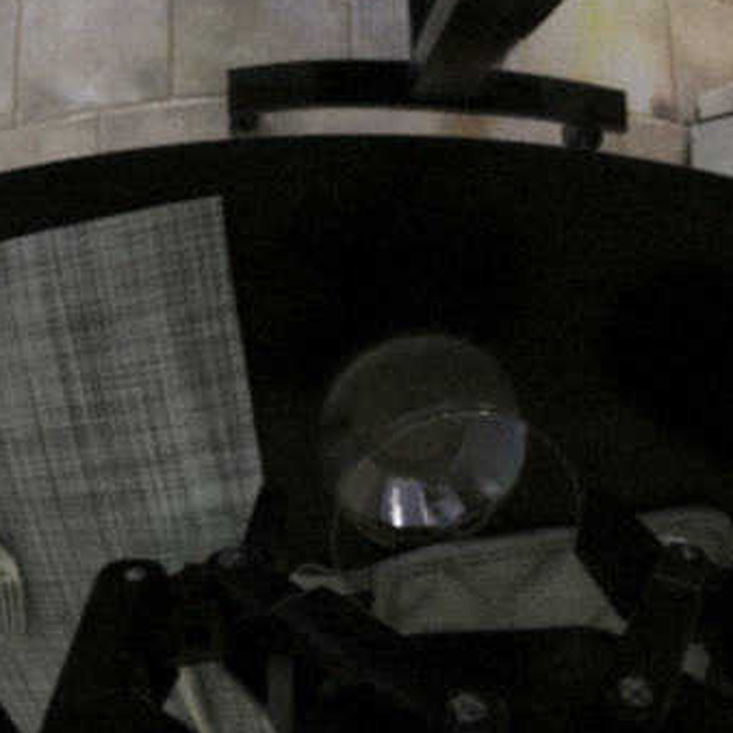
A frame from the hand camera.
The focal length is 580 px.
Measured from the camera, the clear stemless glass at x=439, y=510 is 23.8 cm away.
Of the surface at x=291, y=541 and the surface at x=302, y=621, the one farther from the camera is the surface at x=291, y=541.
Comparing the surface at x=682, y=699 and the surface at x=55, y=560, the smaller distance from the camera belongs to the surface at x=682, y=699.
Taking depth into account, the clear stemless glass at x=439, y=510 and the surface at x=302, y=621 are 16.3 cm apart.
The Euclidean distance from the surface at x=682, y=699 to the surface at x=55, y=560 measures 28.3 cm.
The distance from the camera to the surface at x=285, y=217 exceeds that to the surface at x=506, y=692 by 15.4 cm.
